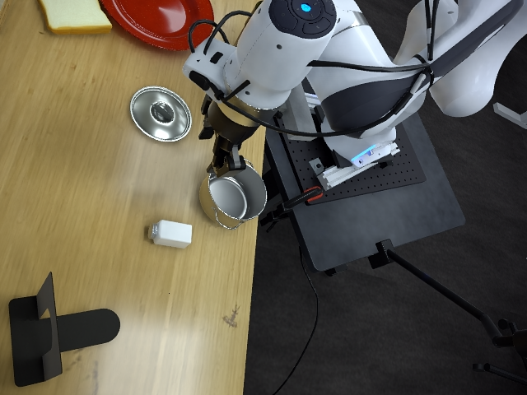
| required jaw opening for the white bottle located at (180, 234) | 2.2 inches |
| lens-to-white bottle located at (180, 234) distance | 30.3 inches |
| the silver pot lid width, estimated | 4.8 inches |
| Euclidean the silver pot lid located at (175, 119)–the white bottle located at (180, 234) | 9.6 inches |
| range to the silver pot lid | 34.8 inches |
